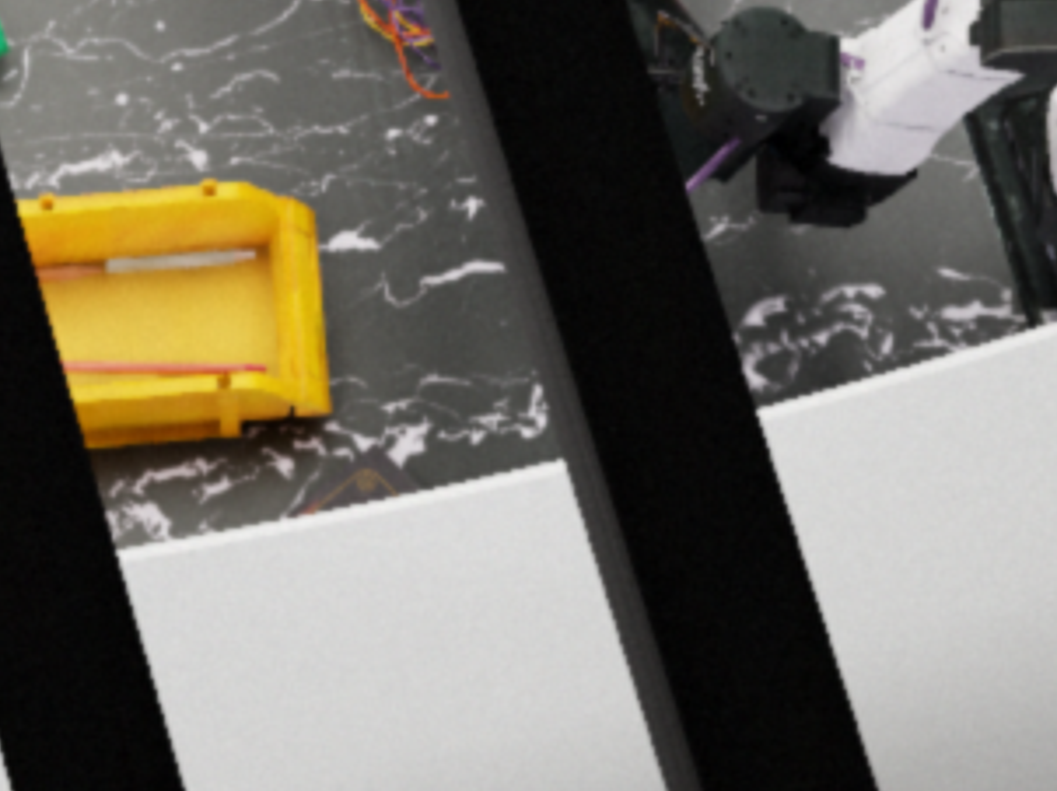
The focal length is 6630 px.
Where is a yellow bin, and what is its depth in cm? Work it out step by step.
Position in the image: (106, 323)
Opposite edges: (164, 189), (186, 440)
Span in pixels = √((186 - 164)² + (440 - 189)²) = 252 px
Actual span ≈ 14.2 cm
Depth = focal length × actual span / span in pixels = 6630 × 14.2 / 252 = 373.6 cm
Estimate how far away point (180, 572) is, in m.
2.689
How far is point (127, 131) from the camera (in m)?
3.722
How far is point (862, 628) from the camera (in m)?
3.027
